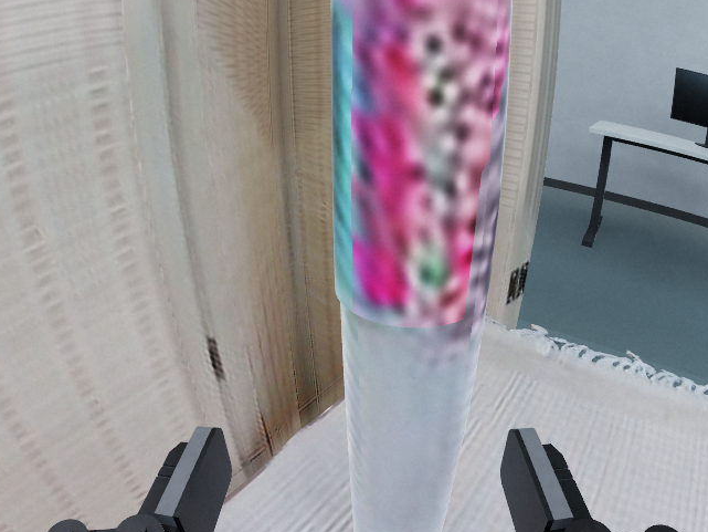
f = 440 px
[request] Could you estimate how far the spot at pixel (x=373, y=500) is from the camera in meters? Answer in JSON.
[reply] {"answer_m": 0.137}
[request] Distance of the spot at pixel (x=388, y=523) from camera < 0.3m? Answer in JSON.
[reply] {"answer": true}
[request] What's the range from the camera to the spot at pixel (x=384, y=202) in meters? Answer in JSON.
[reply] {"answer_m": 0.089}
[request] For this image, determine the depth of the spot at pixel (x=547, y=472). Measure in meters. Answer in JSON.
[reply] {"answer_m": 0.095}
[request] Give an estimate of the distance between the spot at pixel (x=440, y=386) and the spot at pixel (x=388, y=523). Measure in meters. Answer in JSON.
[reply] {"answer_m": 0.070}
